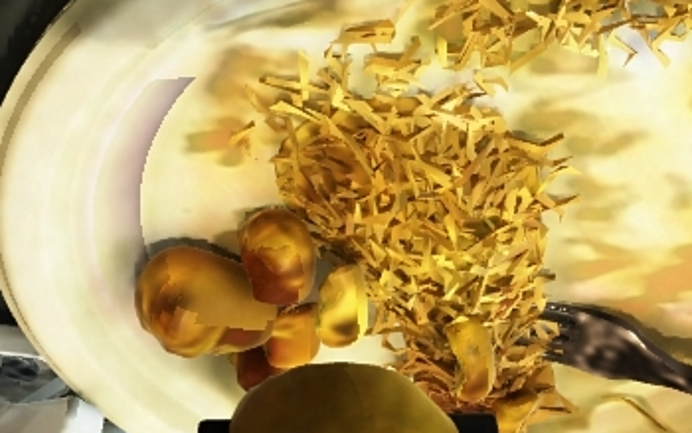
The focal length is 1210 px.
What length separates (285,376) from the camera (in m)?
0.136

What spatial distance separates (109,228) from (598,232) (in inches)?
4.56

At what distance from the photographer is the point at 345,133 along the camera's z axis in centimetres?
26.4

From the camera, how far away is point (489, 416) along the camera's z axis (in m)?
0.139

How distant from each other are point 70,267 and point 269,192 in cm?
5.1

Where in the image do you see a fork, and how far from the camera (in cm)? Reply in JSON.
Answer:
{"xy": [613, 339], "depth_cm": 30.9}

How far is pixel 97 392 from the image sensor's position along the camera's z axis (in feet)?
1.042

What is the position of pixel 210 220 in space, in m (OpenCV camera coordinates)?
(-0.033, 0.001, 0.293)

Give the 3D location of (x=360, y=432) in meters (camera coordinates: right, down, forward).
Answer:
(0.002, 0.023, 0.127)

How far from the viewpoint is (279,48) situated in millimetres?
253

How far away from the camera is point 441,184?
0.265 metres

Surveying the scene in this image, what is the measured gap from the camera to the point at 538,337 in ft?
1.037

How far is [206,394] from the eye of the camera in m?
0.333
